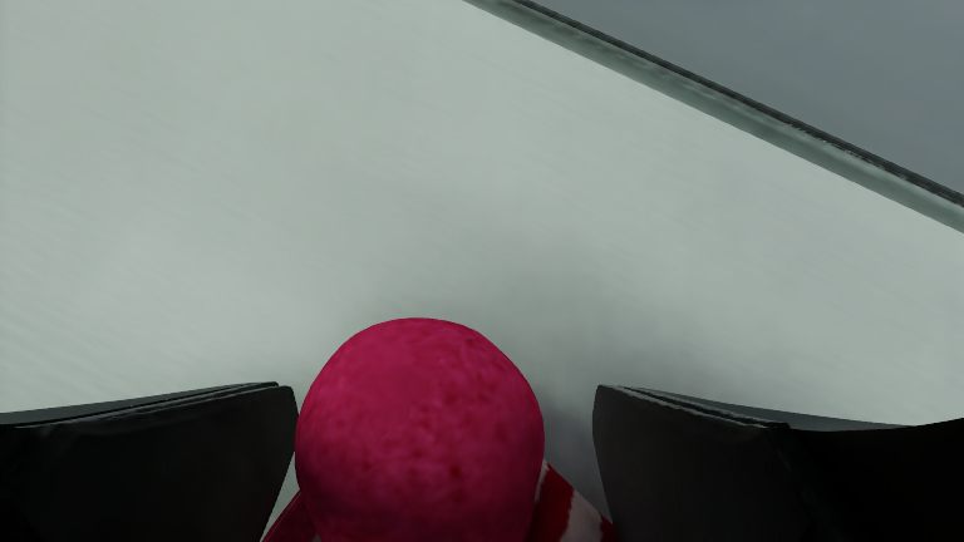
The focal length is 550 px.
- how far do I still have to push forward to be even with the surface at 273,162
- around 0.066 m
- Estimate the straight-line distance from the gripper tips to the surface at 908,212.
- around 0.159 m
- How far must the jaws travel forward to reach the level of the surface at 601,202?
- around 0.066 m
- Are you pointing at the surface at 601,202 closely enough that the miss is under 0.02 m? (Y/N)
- N
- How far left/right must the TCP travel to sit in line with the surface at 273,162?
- left: 0.050 m
